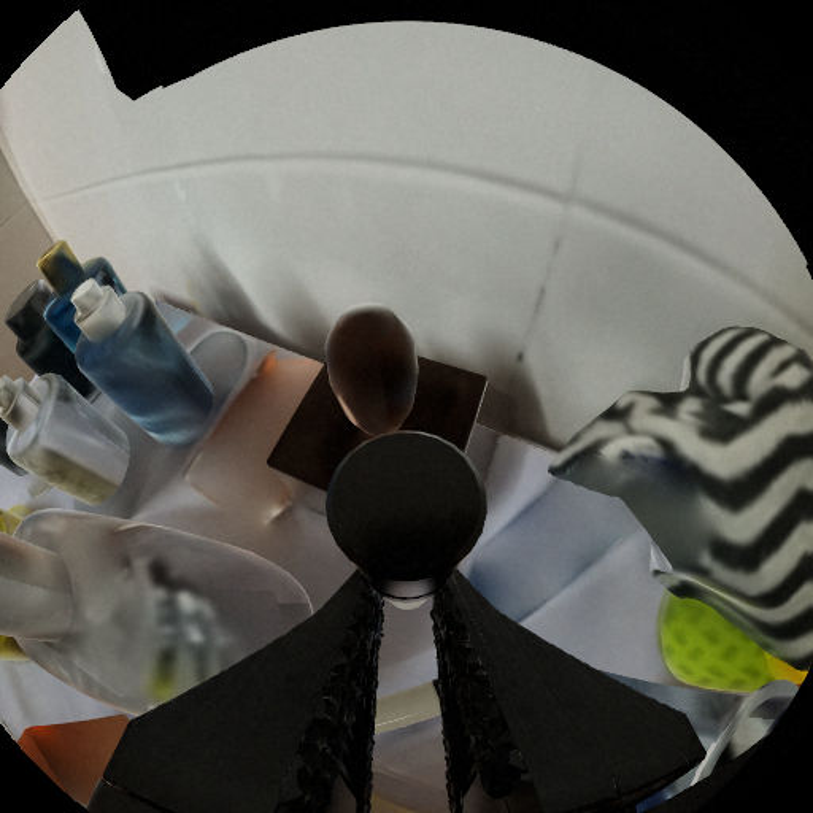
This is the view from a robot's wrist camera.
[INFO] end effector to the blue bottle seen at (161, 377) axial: 72mm
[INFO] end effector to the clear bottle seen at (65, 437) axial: 41mm
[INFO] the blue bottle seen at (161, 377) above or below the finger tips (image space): Above
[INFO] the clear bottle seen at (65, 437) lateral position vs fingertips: 178mm to the left
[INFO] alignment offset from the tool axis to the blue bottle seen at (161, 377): 123mm to the left, 44mm up
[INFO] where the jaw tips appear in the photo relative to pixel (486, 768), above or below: Above
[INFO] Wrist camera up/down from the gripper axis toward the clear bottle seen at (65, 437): Up
